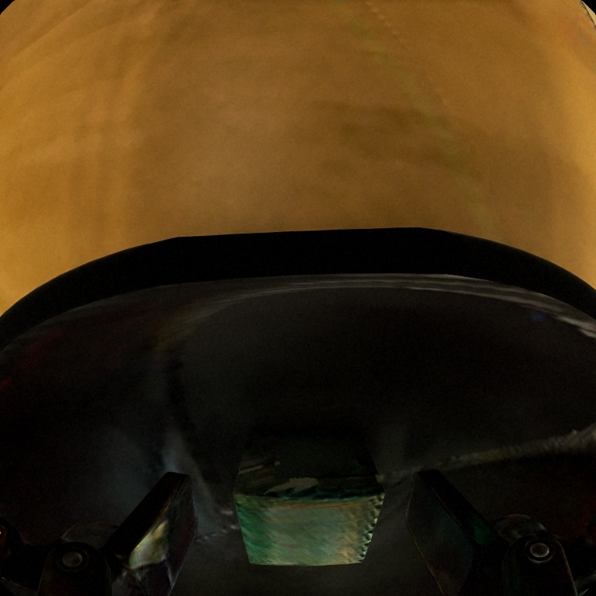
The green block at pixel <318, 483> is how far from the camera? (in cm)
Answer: 6.1
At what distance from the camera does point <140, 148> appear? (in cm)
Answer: 7.3
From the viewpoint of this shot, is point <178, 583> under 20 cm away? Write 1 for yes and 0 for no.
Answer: 1
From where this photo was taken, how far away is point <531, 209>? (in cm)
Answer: 7.7
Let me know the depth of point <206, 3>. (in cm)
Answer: 6.1
